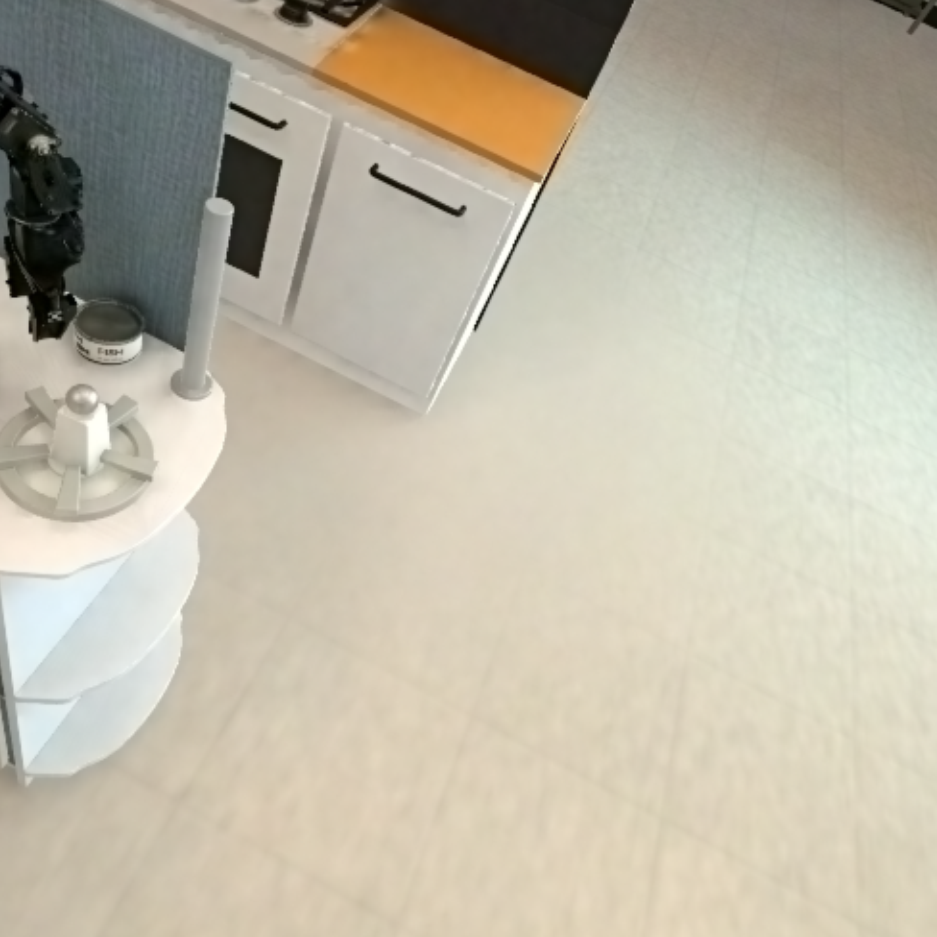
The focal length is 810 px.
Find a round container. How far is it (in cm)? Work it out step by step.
Position in the image: (98, 344)
Opposite edges: (75, 332), (144, 332)
Span in pixels = 144 - 75 = 69 px
Real span ~ 6.2 cm
Distance from the camera = focal length * real span / span in pixels = 810 * 6.2 / 69 = 72.8 cm
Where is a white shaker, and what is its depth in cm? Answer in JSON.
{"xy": [79, 444], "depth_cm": 66.3}
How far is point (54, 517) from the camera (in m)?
0.658
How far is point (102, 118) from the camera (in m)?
0.677
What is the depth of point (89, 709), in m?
1.012
